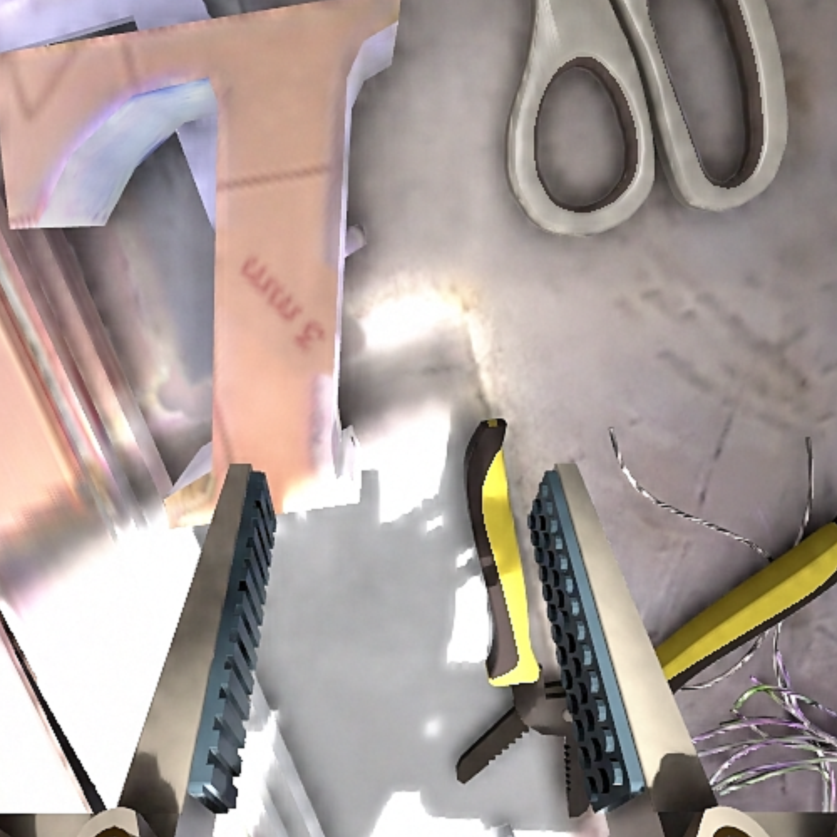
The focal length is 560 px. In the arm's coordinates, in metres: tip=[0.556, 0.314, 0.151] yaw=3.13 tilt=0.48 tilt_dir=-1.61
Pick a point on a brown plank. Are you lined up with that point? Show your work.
Brown plank: at (37, 521)
Where the gripper would land: (389, 387)
Error right in the picture ≈ -0.113 m
Error up in the picture ≈ -0.037 m
Picture right, in the arm's axes = (cos(yaw), sin(yaw)) = (cos(3.13), sin(3.13)) = (-1.000, 0.012)
Picture up, in the arm's axes = (-sin(yaw), cos(yaw)) = (-0.012, -1.000)
Move = error right × picture right + error up × picture up = -0.113 × (-1.000, 0.012) + (-0.037) × (-0.012, -1.000) = (0.113, 0.036) m
Goal = tip + move = (0.556, 0.314) + (0.113, 0.036) = (0.669, 0.350) m
Distance to move = √(0.113² + 0.036²) = 0.119 m
Lined up (within 0.02 m)? 0.119 ≥ 0.02, so no
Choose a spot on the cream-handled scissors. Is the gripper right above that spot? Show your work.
Cream-handled scissors: at (598, 7)
Where the gripper would land: (389, 387)
Error right in the picture ≈ 0.055 m
Error up in the picture ≈ 0.108 m
Picture right, in the arm's axes = (cos(yaw), sin(yaw)) = (cos(3.13), sin(3.13)) = (-1.000, 0.012)
Picture up, in the arm's axes = (-sin(yaw), cos(yaw)) = (-0.012, -1.000)
Move = error right × picture right + error up × picture up = 0.055 × (-1.000, 0.012) + 0.108 × (-0.012, -1.000) = (-0.056, -0.107) m
Goal = tip + move = (0.556, 0.314) + (-0.056, -0.107) = (0.500, 0.207) m
Distance to move = √((-0.056)² + (-0.107)²) = 0.121 m
Lined up (within 0.02 m)? 0.121 ≥ 0.02, so no
